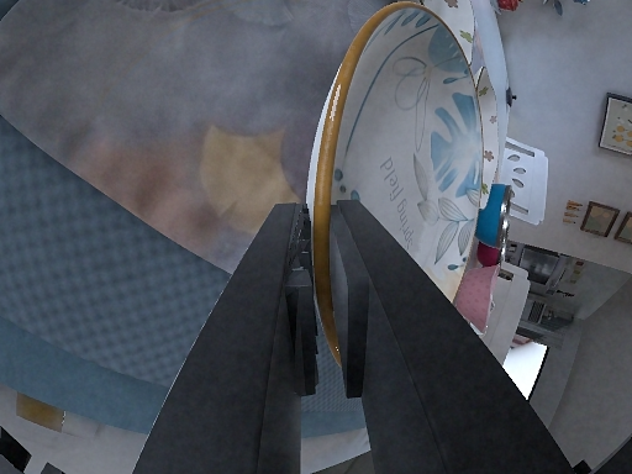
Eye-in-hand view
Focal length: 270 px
the pink patterned bowl at (480, 283) vs point (75, 306) closest: Point (75, 306)
point (361, 441) vs point (304, 195) closest: Point (304, 195)
point (282, 51) vs point (119, 325) closest: Point (119, 325)
